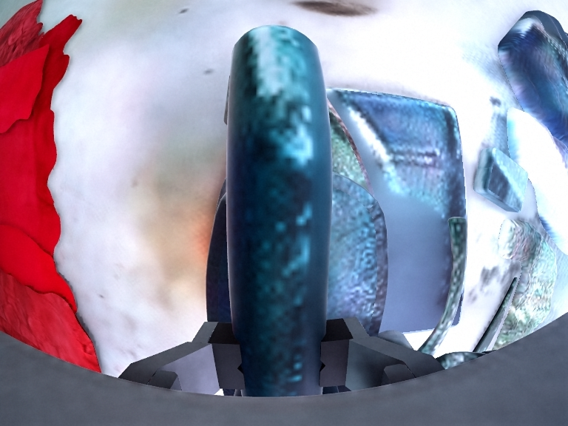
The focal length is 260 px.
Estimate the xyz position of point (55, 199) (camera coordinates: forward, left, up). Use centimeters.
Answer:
(20.4, 25.3, 1.5)

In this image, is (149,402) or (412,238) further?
(412,238)

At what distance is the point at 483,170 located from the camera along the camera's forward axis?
0.615ft

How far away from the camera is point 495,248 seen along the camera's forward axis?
20.5cm

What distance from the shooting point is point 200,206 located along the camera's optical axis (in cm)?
20.4

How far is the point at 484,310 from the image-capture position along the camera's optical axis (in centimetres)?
21.1

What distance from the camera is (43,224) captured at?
204 millimetres

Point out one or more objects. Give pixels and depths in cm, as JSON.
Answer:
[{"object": "small box", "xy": [492, 176], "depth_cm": 17.8}, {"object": "pale green rag", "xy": [513, 237], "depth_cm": 19.3}]

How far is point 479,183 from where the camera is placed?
7.46 inches

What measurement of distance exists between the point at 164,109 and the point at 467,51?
314 mm

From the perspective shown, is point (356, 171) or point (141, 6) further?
point (141, 6)

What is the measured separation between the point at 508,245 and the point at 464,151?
114 mm

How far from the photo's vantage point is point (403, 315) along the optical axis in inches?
7.91

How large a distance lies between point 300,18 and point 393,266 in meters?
0.237

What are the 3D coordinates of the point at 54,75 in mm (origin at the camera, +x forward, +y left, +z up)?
(189, 278, 167)

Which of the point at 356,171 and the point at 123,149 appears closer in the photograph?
the point at 356,171

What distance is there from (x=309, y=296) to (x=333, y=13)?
0.811ft

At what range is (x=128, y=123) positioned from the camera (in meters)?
0.198
